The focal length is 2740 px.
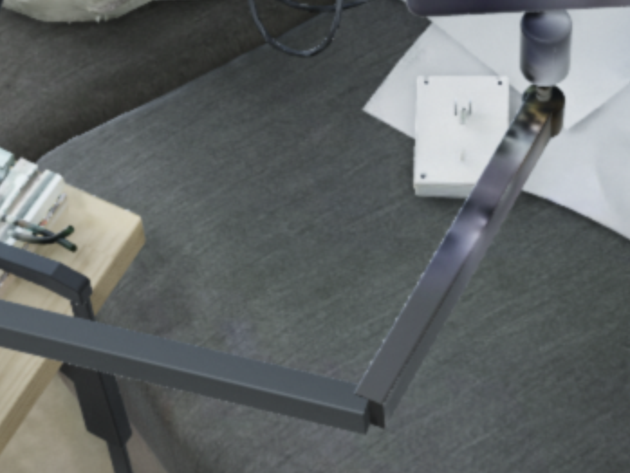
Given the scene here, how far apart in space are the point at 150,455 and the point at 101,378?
1.709 feet

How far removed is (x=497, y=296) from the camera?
2300mm

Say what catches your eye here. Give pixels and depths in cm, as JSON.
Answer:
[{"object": "white paper sheet", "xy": [600, 154], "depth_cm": 238.4}]

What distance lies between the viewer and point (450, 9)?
5.140 ft

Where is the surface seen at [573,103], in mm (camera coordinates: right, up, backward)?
(226, 116, -2413)

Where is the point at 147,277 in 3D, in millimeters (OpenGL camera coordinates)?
(-142, -34, -2323)

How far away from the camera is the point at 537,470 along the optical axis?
2197 mm

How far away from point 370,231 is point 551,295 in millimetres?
164

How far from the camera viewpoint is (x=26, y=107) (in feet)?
7.960

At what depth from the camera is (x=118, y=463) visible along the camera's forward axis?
217.9cm

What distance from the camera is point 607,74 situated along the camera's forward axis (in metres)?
2.432

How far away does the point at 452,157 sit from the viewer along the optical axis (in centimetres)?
236.6

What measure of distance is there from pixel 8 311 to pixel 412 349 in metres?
0.234

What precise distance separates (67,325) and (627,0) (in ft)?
1.209

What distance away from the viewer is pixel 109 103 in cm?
244.5
